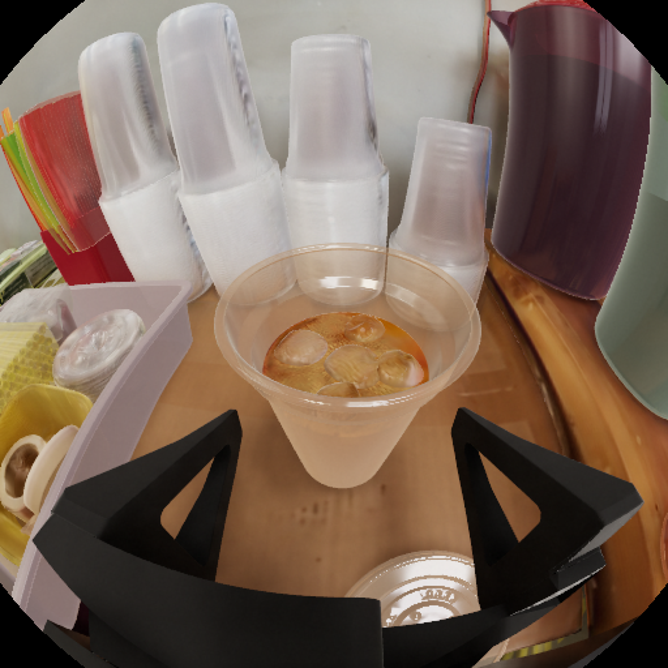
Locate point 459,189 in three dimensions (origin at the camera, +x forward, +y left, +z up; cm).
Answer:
(17.0, -8.8, 10.1)

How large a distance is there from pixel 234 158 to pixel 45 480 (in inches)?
9.07

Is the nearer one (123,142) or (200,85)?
(200,85)

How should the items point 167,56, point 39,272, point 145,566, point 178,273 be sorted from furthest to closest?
point 39,272, point 178,273, point 167,56, point 145,566

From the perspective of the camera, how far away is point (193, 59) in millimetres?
108

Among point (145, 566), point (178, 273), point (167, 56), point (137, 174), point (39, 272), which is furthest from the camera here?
point (39, 272)

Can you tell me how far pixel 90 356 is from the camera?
0.17m

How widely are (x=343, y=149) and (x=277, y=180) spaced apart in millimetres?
67

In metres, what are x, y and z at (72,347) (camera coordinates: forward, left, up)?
(0.179, 0.232, -0.012)

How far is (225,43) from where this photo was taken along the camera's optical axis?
110 millimetres

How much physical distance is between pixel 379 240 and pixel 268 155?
0.12 meters

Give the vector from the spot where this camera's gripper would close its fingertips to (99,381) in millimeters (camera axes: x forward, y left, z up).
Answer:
(46, 173, 2)

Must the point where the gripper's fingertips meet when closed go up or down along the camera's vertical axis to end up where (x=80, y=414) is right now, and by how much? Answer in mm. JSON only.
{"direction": "down", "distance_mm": 18}

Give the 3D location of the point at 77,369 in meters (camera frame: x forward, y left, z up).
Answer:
(0.160, 0.201, -0.028)

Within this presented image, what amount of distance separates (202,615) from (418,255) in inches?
9.16

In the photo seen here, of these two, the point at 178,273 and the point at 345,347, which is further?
the point at 178,273

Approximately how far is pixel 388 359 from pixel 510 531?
0.08 meters

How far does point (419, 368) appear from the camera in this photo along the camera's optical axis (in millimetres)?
108

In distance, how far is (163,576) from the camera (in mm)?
29

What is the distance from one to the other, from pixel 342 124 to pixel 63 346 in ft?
0.95

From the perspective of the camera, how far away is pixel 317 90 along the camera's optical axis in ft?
0.46

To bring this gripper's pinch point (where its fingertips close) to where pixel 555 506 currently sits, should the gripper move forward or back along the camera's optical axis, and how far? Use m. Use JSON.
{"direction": "back", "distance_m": 0.066}

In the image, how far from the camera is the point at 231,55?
12.0cm

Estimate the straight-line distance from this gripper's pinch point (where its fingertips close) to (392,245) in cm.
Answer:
17.1

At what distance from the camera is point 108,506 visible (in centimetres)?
3.8

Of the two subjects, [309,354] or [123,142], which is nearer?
[309,354]

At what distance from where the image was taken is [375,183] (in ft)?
0.62
